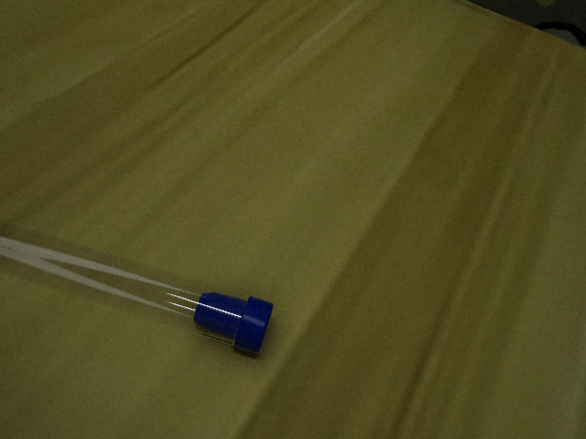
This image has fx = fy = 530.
In this picture, how far from the camera is pixel (x=227, y=85) (cm)? Don't use digits.
Answer: twenty-five centimetres
Depth of pixel (x=582, y=287) from the viewer (cm)? Don't use digits.
Answer: twenty-one centimetres
Assess if the clear test tube at (x=216, y=305) is at a larger distance from the camera than pixel (x=472, y=270). Yes or no?
Answer: no
depth of pixel (x=367, y=387)
(Unit: cm) Don't use digits.
Answer: sixteen centimetres
What's the distance from my viewpoint to pixel (x=252, y=310) (cm)? Don't use digits.
Answer: sixteen centimetres
Estimate depth: pixel (x=105, y=161). (Unit: cm) Don't use digits.
Answer: twenty centimetres
